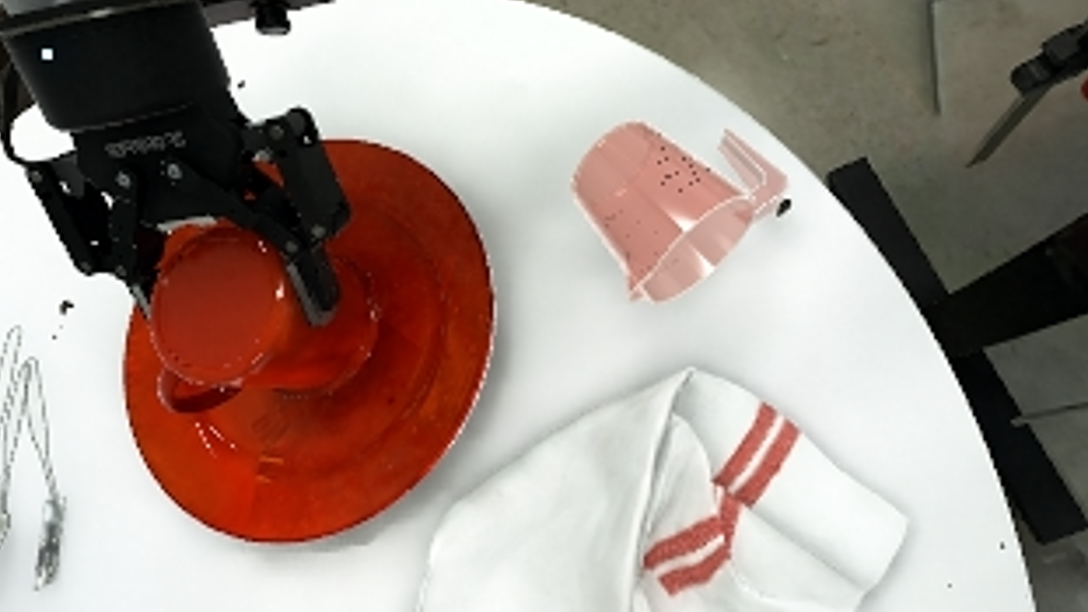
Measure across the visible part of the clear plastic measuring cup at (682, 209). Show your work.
Real size ≈ 10.6 cm
Edge pixels: (609, 133), (727, 257)
Size in the image = √((727 - 609)² + (257 - 133)²) = 171 px
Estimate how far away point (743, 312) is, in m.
0.392
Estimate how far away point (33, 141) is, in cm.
54.4
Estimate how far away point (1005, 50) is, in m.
1.138
